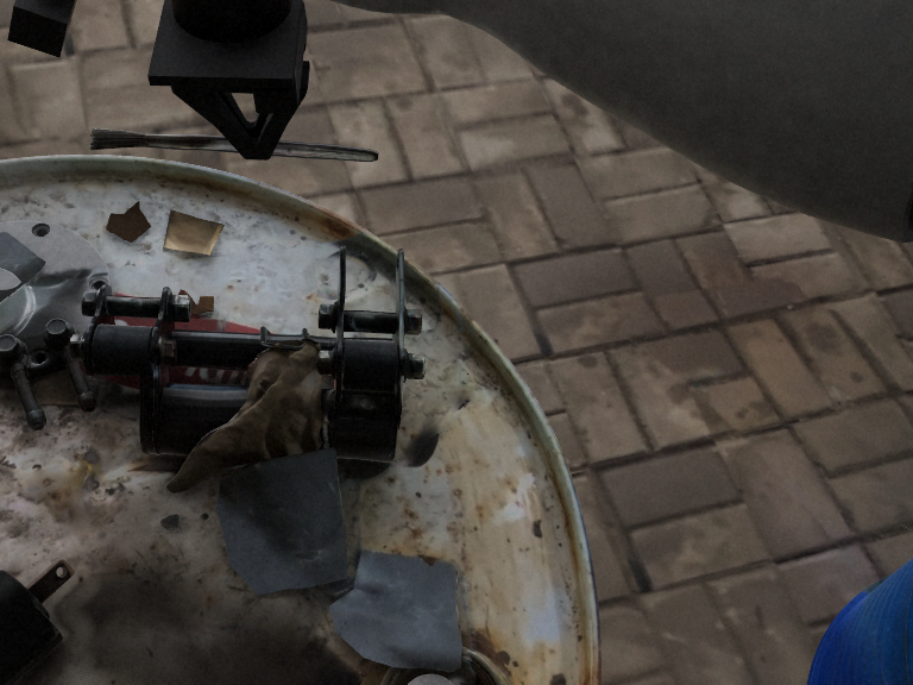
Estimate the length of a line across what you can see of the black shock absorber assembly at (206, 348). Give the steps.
Physical size ~ 19.5 cm
Opposite edges: (68, 344), (425, 355)
Size in the image = sqrt((425 - 68)**2 + (355 - 344)**2) = 357 px
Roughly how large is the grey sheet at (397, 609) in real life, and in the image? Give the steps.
Physical size ~ 6.8 cm
Opposite edges: (331, 604), (458, 615)
Size in the image = sqrt((458 - 331)**2 + (615 - 604)**2) = 127 px
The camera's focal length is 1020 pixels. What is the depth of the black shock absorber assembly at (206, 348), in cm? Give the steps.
Depth = focal length * physical size / size in the image = 1020 * 19.5 / 357 = 55.7 cm
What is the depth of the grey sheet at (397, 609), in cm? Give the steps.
Depth = focal length * physical size / size in the image = 1020 * 6.8 / 127 = 54.6 cm
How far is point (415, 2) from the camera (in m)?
0.316
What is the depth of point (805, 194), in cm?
24.3
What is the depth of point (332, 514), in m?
0.565
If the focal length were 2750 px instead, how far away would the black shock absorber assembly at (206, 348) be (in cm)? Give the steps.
Depth = focal length * physical size / size in the image = 2750 * 19.5 / 357 = 150.2 cm
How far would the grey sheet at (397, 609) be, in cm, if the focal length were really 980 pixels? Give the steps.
Depth = focal length * physical size / size in the image = 980 * 6.8 / 127 = 52.5 cm
